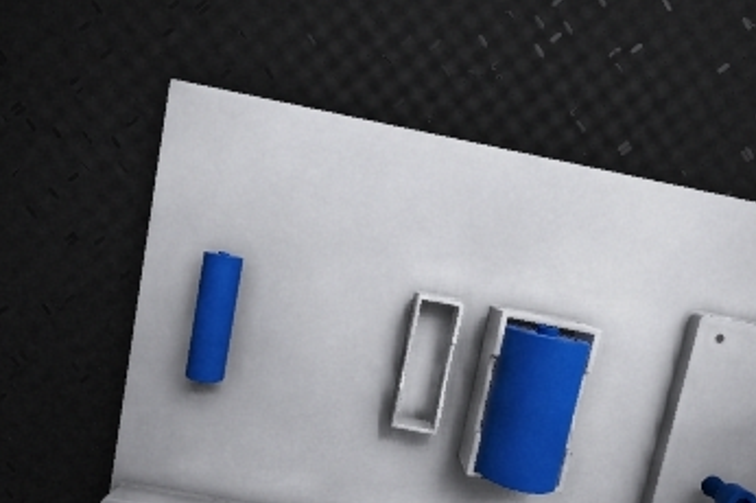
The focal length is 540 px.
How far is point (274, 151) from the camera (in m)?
0.215
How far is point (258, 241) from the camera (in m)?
0.219
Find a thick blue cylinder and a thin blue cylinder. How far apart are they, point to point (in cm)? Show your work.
Thick blue cylinder: at (532, 372), depth ≈ 19.6 cm
Thin blue cylinder: at (213, 359), depth ≈ 21.0 cm
Offset in the image plane ≈ 12.0 cm
Depth offset = 21.0 − 19.6 = 1.4 cm
Total distance = √(offset in the image plane² + depth offset²) = √(12.0² + 1.4²) = 12.1 cm
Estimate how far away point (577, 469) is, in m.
0.233
